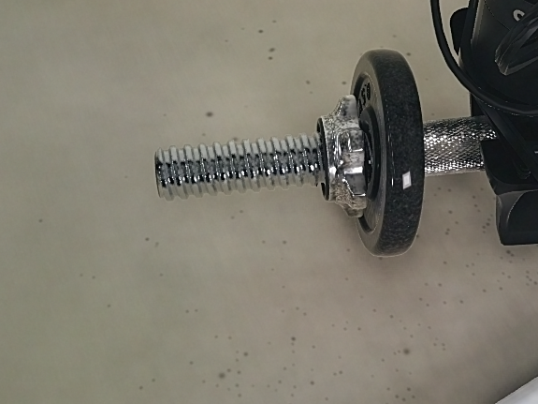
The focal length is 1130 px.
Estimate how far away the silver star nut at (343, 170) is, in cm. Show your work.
Real size: about 5.2 cm
Opposite edges: (338, 100), (347, 215)
Size in the image = sqrt((347 - 338)^2 + (215 - 100)^2) = 115 px
Distance from the camera = focal length * real size / size in the image = 1130 * 5.2 / 115 = 51.1 cm
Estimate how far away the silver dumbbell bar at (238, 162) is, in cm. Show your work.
Real size: about 2.2 cm
Opposite edges: (237, 143), (242, 193)
Size in the image = sqrt((242 - 237)^2 + (193 - 143)^2) = 50 px
Distance from the camera = focal length * real size / size in the image = 1130 * 2.2 / 50 = 49.7 cm
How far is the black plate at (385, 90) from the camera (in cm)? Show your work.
Real size: about 9.0 cm
Opposite edges: (384, 48), (392, 256)
Size in the image = sqrt((392 - 384)^2 + (256 - 48)^2) = 208 px
Distance from the camera = focal length * real size / size in the image = 1130 * 9.0 / 208 = 48.9 cm
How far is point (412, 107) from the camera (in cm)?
46.7
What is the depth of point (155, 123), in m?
0.577
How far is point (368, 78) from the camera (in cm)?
50.6
